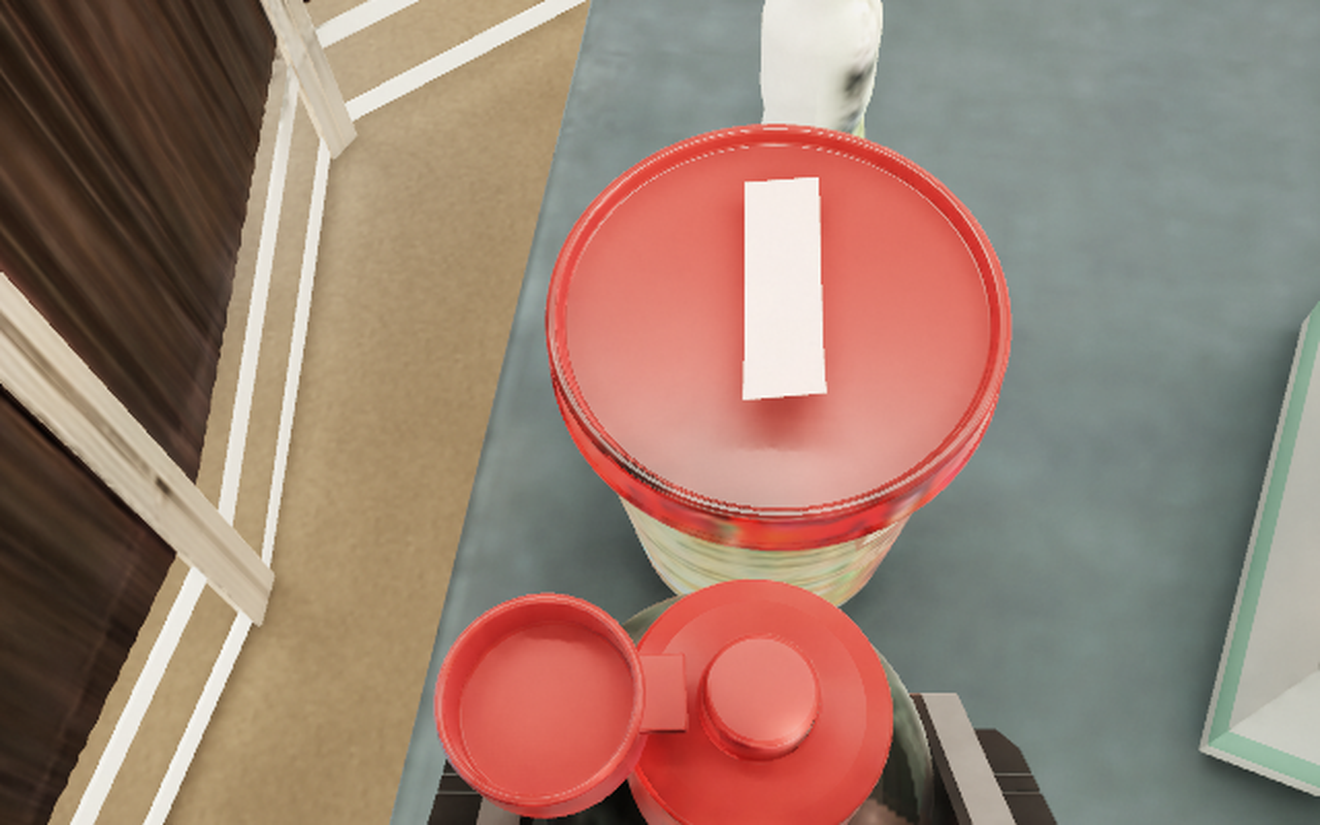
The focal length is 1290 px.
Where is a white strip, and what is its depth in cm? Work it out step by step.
Pixel: (790, 252)
Endpoints: (744, 289), (820, 287)
Size in the image = √((820 - 744)² + (289 - 287)²) = 76 px
Physical size ≈ 1.9 cm
Distance from the camera = focal length · physical size / size in the image = 1290 · 1.9 / 76 = 32.2 cm
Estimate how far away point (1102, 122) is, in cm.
49.6
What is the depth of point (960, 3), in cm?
52.7
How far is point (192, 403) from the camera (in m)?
1.048
